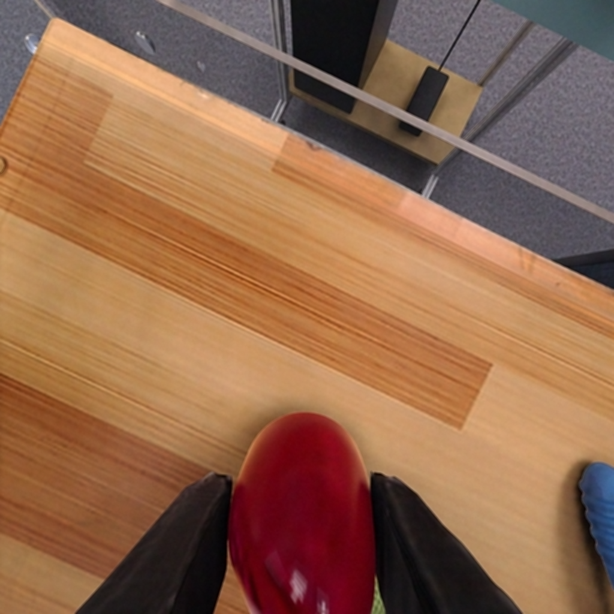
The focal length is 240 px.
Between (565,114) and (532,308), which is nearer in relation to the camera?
(532,308)

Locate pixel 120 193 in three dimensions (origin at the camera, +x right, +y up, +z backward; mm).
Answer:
(-76, 46, -96)

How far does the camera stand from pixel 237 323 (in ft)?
0.319

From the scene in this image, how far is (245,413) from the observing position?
98 millimetres

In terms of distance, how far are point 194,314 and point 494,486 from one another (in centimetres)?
14.5

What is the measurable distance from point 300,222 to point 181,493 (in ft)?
0.313

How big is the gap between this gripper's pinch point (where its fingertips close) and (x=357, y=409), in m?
0.040

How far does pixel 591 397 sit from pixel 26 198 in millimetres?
246

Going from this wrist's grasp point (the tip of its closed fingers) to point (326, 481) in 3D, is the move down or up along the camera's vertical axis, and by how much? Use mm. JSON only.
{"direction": "up", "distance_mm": 17}

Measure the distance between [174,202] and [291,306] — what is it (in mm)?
64

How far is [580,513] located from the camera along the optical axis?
10.0 cm

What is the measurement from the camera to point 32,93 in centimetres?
9.5

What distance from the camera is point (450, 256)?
98mm

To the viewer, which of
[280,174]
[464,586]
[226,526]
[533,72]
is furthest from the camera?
[533,72]

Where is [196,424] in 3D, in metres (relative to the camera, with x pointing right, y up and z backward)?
(-0.046, -0.049, -0.098)

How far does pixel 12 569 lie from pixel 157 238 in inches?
5.91

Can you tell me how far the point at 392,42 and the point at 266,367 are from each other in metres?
0.887

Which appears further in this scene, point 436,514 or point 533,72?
point 533,72

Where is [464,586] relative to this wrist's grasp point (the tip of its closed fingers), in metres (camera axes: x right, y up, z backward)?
(0.028, 0.011, 0.029)

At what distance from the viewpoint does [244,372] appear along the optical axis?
0.321ft

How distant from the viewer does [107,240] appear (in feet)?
0.316

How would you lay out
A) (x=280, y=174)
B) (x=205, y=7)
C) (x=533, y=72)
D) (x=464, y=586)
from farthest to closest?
1. (x=205, y=7)
2. (x=533, y=72)
3. (x=280, y=174)
4. (x=464, y=586)

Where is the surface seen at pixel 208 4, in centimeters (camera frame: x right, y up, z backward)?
(-28.1, 86.7, -67.9)

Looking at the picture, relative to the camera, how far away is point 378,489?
2.45 inches

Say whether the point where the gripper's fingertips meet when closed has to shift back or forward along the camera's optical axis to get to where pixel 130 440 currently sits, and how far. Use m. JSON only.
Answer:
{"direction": "forward", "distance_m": 0.028}

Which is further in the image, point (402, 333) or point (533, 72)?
point (533, 72)

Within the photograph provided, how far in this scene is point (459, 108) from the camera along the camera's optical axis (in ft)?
1.981
